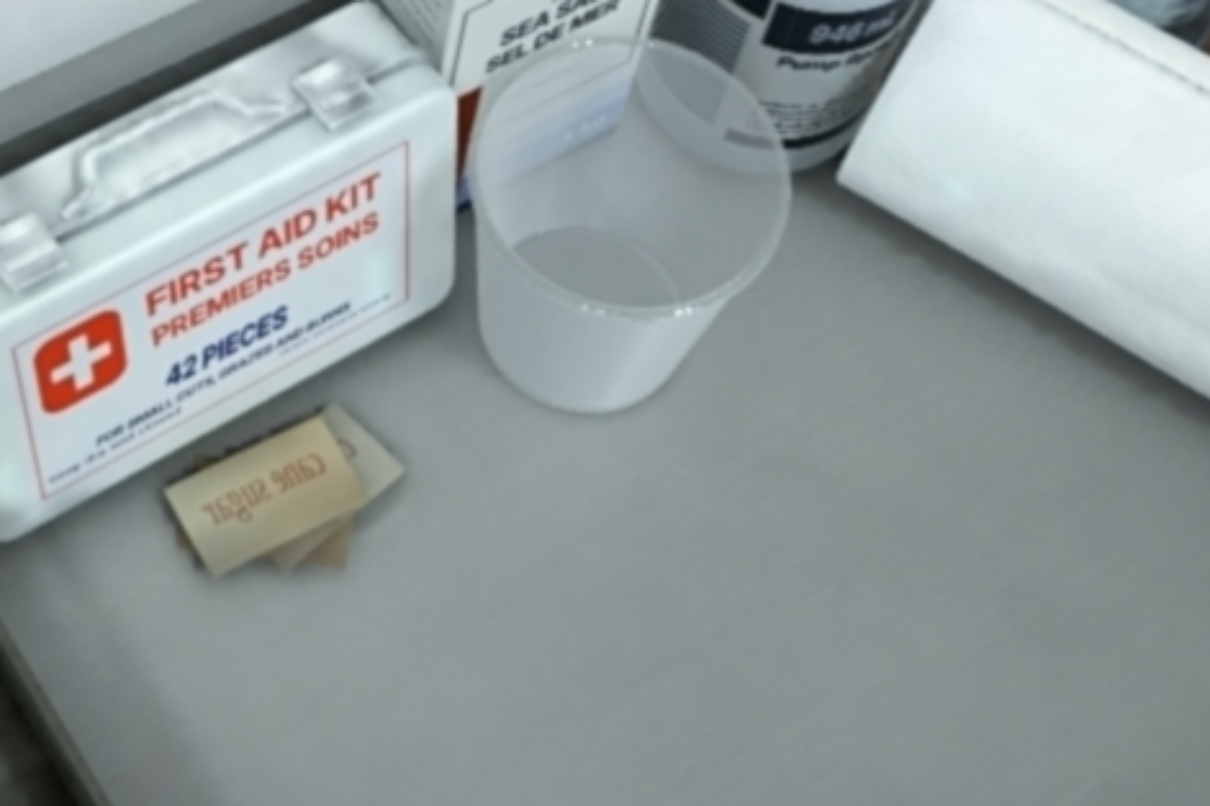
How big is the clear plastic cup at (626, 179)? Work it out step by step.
True span ≈ 13.5 cm
Edges: (485, 343), (721, 69)
Apparent span = √((721 − 485)² + (343 − 69)²) = 362 px
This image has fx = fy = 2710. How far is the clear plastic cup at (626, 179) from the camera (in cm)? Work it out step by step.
Distance from the camera = focal length × true span / apparent span = 2710 × 13.5 / 362 = 101.1 cm
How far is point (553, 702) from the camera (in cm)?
96.2
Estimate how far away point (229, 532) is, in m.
0.965
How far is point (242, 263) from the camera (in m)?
0.917
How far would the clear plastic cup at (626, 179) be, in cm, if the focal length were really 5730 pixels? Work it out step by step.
Distance from the camera = focal length × true span / apparent span = 5730 × 13.5 / 362 = 213.7 cm
